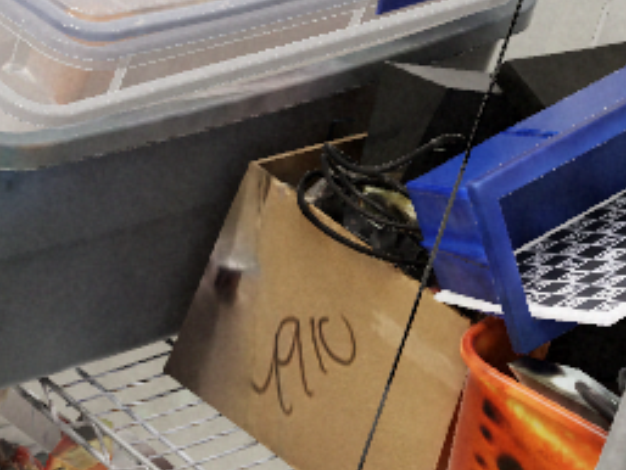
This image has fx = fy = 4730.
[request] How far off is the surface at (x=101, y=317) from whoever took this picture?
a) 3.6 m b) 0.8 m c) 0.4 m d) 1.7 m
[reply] a
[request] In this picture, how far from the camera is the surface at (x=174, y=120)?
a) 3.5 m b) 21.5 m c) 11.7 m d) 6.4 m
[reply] a
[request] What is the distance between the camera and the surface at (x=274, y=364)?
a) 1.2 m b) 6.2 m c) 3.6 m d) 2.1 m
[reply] c
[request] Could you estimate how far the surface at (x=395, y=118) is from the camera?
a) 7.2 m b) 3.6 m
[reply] b
